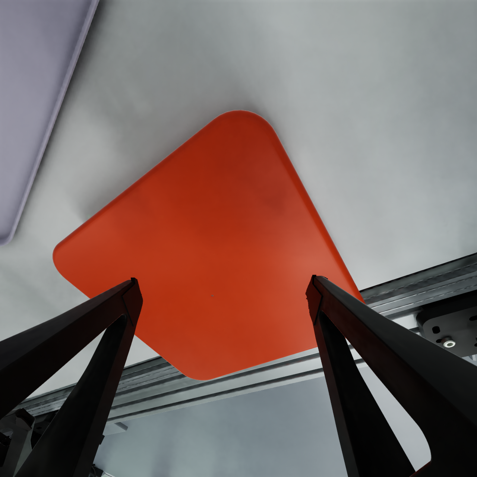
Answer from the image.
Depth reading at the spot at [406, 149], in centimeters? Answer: 15.7 cm
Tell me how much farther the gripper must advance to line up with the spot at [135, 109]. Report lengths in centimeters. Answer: 11.2 cm
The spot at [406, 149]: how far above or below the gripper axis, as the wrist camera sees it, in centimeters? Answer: up by 4.6 cm
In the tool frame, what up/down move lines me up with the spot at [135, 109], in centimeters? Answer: up by 7.2 cm
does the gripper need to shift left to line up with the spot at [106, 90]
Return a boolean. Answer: true
